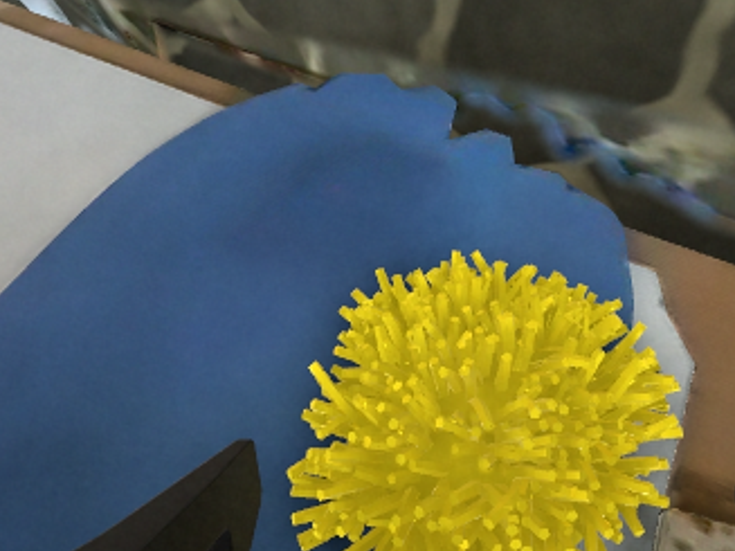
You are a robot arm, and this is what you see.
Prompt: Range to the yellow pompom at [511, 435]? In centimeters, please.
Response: About 12 cm.

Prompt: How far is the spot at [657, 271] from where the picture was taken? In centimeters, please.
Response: It's about 19 cm away.

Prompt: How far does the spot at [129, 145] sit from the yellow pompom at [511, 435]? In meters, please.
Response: 0.20 m

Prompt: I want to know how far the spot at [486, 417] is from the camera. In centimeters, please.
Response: I'd estimate 12 cm.

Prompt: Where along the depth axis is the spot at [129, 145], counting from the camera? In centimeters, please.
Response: That's 24 cm.

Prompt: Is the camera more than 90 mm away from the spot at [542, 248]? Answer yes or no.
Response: yes

